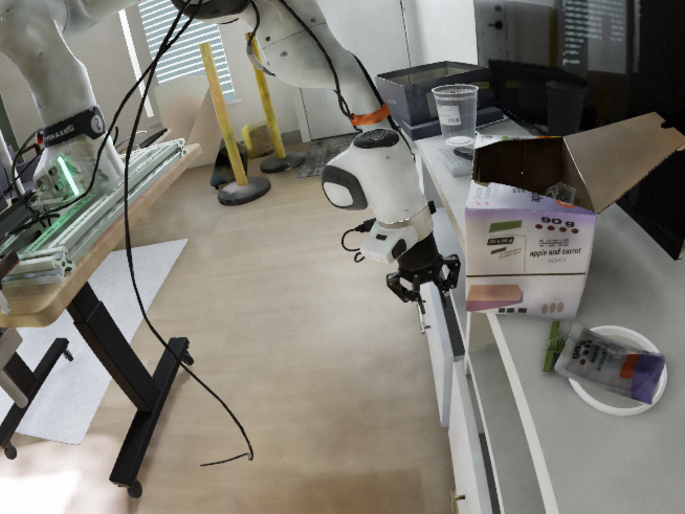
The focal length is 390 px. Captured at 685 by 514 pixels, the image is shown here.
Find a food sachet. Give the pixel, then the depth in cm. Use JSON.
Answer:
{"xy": [595, 351], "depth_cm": 33.1}

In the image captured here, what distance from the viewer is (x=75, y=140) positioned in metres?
0.538

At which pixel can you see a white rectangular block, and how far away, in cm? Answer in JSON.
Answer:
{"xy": [457, 163], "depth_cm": 76.5}

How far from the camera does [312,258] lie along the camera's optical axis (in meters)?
1.702

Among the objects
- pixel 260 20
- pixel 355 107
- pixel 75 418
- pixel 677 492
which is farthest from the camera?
pixel 75 418

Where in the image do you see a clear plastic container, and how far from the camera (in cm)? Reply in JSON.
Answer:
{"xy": [460, 97], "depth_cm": 83.0}

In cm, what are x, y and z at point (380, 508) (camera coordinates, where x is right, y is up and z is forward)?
(9.0, -57.9, 77.1)

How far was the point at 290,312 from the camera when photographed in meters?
1.420

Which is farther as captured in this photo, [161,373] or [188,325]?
[188,325]

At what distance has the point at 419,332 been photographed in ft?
4.029

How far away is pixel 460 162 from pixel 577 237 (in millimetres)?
460

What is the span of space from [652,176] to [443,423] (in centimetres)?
66.1

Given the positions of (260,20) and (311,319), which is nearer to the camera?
(260,20)

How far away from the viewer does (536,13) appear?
0.626 meters

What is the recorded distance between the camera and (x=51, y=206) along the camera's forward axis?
569 millimetres

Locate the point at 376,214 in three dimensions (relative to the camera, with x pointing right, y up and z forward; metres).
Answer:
(0.054, 0.068, 0.615)

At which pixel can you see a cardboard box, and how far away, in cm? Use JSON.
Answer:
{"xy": [535, 259], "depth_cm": 37.5}

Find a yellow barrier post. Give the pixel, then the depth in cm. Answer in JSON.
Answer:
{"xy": [242, 194], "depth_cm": 236.0}

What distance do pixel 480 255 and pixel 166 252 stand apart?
1.927m

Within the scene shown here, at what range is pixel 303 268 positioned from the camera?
5.400 feet

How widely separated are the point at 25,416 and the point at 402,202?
1.573 meters

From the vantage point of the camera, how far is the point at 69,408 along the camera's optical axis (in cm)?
111.1
